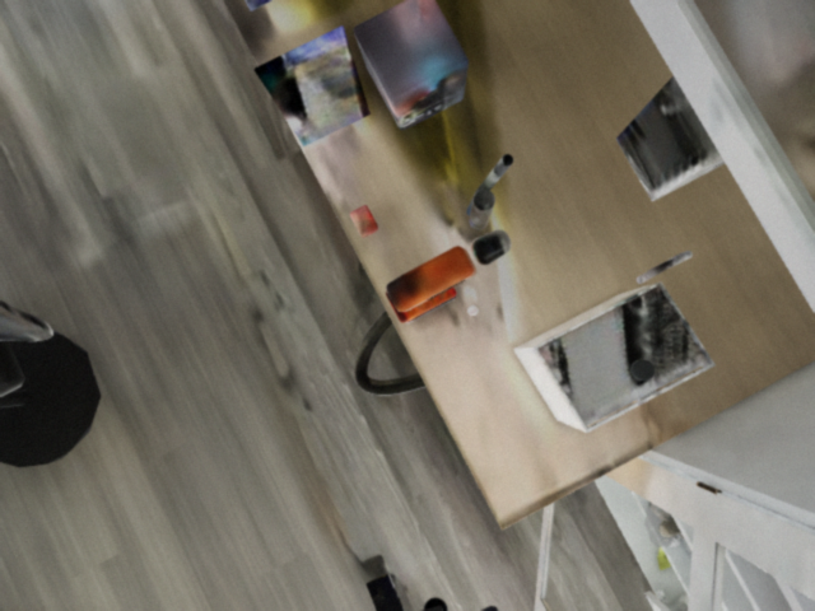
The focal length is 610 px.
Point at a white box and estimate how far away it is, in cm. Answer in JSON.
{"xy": [609, 369], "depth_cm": 93.8}
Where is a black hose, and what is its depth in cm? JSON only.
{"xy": [390, 385], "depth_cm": 190.1}
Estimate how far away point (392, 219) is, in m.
1.152
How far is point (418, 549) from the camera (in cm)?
199.7
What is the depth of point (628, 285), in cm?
113.8
